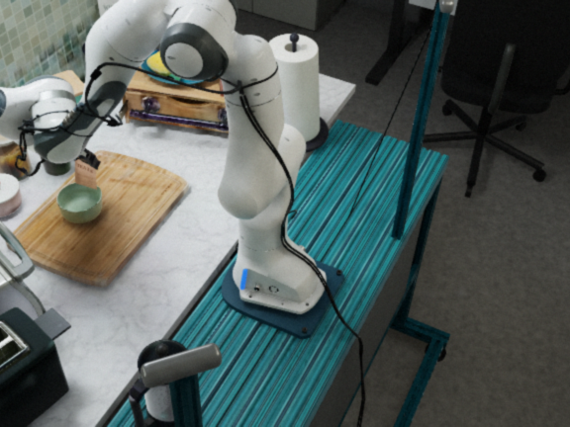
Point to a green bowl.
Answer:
[70,199]

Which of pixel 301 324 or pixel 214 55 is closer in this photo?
pixel 214 55

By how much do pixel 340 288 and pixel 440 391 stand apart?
98.7cm

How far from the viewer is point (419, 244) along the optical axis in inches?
91.65

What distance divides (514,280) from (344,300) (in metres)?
1.413

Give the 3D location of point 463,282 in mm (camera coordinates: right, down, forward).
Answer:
(710, 273, 2918)

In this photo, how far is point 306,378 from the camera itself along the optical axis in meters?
1.599

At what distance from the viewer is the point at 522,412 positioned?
8.250 ft

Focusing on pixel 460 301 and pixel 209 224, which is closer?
pixel 209 224

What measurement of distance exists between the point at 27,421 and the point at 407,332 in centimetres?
150.7

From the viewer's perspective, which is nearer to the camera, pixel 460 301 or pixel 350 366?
pixel 350 366

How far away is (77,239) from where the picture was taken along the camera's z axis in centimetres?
182.7

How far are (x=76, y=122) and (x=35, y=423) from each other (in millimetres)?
618

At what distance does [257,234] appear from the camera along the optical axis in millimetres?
1590

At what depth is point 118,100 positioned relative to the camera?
1.409 meters

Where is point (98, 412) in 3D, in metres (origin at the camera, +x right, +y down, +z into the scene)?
(-0.385, 0.411, 1.517)

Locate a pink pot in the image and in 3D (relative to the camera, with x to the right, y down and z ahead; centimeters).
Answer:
[6,211], at (-71.4, -0.6, 188.6)

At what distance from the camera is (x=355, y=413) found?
249.2cm

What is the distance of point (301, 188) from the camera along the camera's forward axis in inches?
79.73
